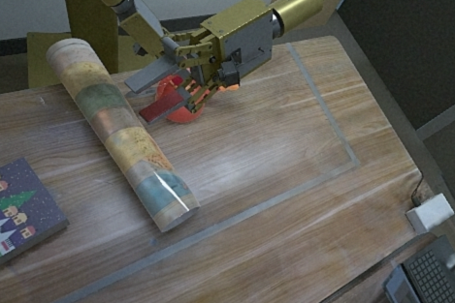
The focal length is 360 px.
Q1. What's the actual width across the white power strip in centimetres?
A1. 7.5 cm

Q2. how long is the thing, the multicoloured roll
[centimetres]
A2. 48.6 cm

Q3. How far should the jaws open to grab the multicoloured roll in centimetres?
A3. 9.0 cm

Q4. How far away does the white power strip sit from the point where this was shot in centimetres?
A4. 103.6 cm

